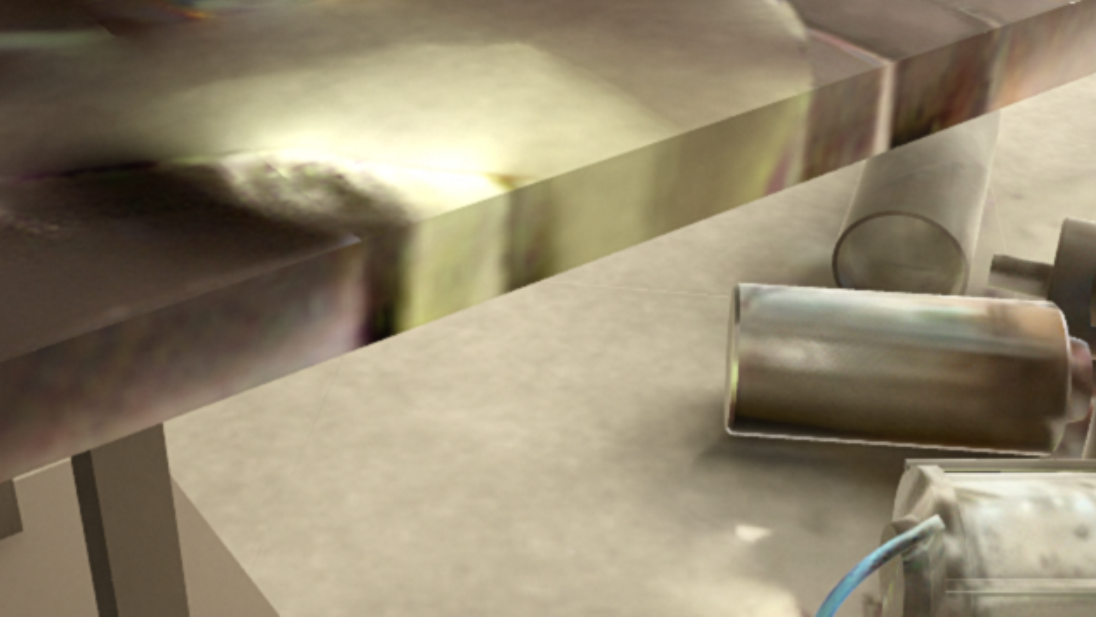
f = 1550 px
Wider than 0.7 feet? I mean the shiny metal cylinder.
No.

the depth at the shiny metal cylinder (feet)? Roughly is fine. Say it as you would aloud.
Four feet.

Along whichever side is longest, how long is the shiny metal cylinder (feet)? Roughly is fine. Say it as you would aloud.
One foot.

